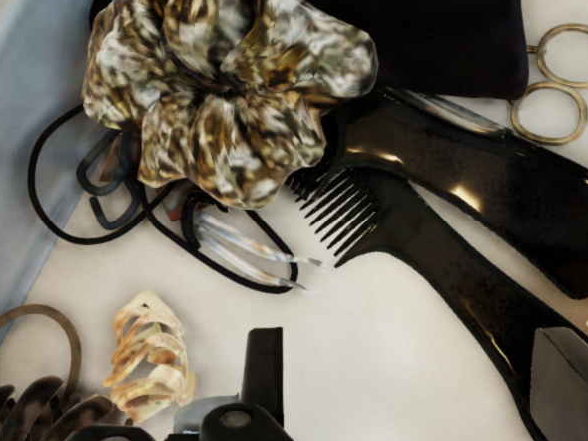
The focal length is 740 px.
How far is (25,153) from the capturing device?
0.322 m

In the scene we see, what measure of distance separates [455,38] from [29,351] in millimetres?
235

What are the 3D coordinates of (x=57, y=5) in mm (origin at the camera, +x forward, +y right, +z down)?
(303, -96, -88)

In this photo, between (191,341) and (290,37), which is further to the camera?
(191,341)

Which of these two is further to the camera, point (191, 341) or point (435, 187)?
point (191, 341)

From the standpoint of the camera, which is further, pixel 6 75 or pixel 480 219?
pixel 6 75

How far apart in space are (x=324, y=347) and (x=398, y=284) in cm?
3.9

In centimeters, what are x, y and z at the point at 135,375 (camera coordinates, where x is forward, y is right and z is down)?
(32.5, -7.0, 6.8)

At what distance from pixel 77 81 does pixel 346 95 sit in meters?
0.128

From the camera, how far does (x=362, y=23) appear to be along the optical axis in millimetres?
293

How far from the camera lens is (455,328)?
0.281 meters

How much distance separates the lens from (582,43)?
280 millimetres

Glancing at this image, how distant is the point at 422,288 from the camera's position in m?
0.287

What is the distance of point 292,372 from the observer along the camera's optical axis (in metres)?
0.301

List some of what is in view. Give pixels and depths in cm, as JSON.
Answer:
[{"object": "small hair tie", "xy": [124, 165], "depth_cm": 32.8}, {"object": "scrunchie", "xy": [170, 65], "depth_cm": 27.4}, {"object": "black comb", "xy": [529, 197], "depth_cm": 27.0}, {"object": "clear curved prongs", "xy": [213, 224], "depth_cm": 31.7}]

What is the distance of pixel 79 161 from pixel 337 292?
0.456ft

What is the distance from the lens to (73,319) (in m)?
0.340

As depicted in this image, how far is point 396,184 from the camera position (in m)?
0.293
